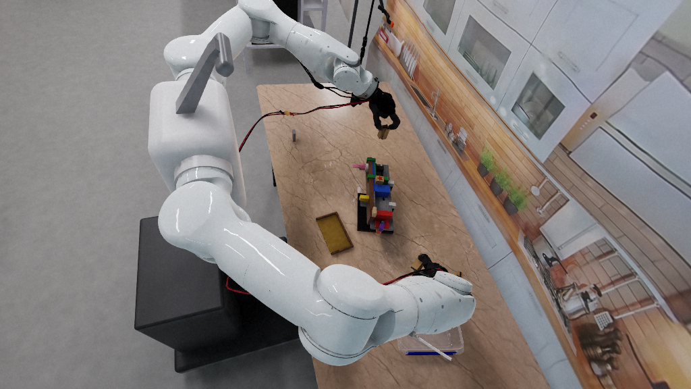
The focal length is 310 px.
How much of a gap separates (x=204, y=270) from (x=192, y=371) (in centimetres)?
71.4

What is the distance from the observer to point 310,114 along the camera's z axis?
4.800 ft

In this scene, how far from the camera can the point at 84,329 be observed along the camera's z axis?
4.892 feet

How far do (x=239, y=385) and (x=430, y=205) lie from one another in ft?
3.955

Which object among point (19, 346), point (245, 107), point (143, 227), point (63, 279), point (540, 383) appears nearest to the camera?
point (540, 383)

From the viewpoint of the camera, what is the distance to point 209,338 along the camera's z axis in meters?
1.290

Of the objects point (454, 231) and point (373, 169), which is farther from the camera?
point (454, 231)

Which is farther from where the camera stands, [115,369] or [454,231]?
[115,369]

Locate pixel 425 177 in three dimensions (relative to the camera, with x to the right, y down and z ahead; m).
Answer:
(0.344, -0.071, 1.348)

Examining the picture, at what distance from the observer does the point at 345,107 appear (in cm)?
152.8

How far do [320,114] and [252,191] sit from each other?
2.765 ft

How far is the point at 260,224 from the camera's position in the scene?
1.930m

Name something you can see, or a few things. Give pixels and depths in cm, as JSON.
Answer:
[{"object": "yellow tray", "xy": [332, 227], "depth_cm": 114.2}, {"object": "rail", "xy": [369, 206], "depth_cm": 101.6}]

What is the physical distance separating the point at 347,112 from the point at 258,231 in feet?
3.671

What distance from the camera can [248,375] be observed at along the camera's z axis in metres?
1.486

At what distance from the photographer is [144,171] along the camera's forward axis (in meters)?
2.020

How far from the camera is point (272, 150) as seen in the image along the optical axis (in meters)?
1.308

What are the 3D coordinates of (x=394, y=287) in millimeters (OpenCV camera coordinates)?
(80, 152, 515)
